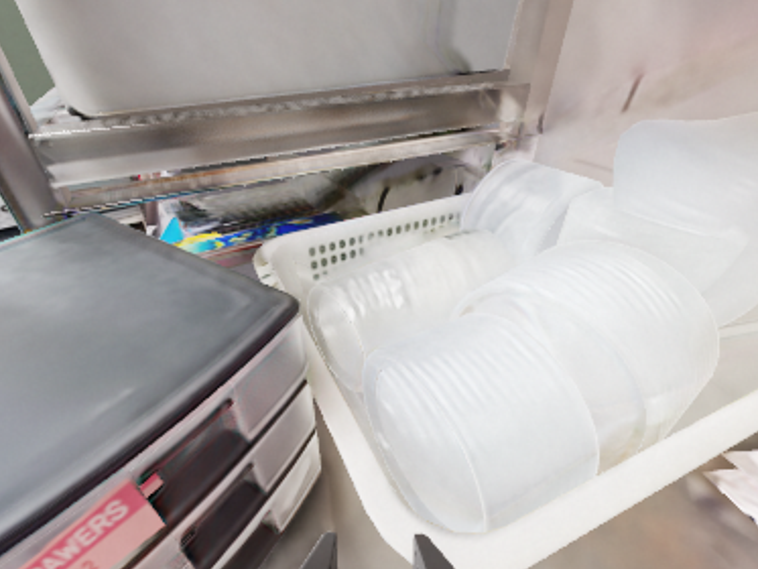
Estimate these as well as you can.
[request] Which side of the fingers is the stacked drawer box seen at (135,480) on, and how far over? (in inches) Format: JSON Count right as positive.
[reply] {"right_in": -3.3}
[request] How much should the hand move in the plane at right angles to the fingers to point right at the grey plastic tub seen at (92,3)? (in inches) Format: JSON Use signs: + is right and up.
[reply] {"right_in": -7.5, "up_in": 9.4}
[request] Quick one: lateral offset from the jaws to point (185,297)? (in inches) Format: JSON Count right as positive.
[reply] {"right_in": -3.8}
[request] Based on this wrist cam shot, is point (657,230) left of where the TCP is now? Format: JSON
[reply] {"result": false}
[request] How far away does the grey plastic tub sit from the point where this was shot? (in inches) Format: JSON
[reply] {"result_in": 10.4}
[request] Along the tool's pointing axis, how far past the tip is point (657,230)? (in inches) Format: JSON
[reply] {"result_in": 7.9}
[request] Looking down the gripper's axis, how far ahead of the tips is point (185,297)? (in inches) Format: JSON
[reply] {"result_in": 4.6}
[request] Sideways, where's point (431,472) compared to the fingertips? (in inches) Format: JSON Positive means right.
[reply] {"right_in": 1.6}
